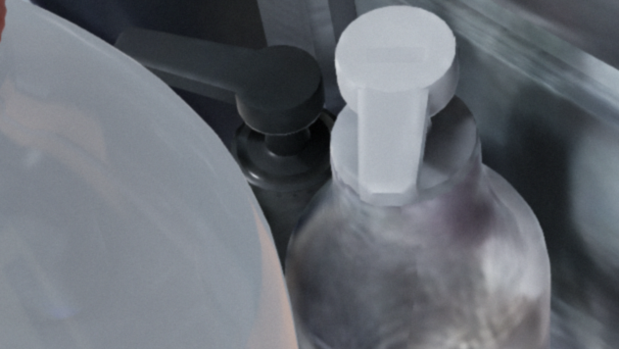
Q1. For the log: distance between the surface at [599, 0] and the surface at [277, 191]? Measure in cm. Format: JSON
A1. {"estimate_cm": 9.7}

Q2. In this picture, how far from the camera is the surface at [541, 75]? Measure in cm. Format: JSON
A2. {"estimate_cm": 41.5}

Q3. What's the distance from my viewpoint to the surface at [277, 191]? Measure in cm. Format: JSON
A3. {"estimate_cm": 42.2}

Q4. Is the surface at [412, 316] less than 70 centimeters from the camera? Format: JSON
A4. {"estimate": true}

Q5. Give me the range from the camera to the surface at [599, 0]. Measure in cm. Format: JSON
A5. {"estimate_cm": 35.8}

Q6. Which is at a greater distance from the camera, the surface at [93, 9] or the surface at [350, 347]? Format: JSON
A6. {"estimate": "surface at [93, 9]"}

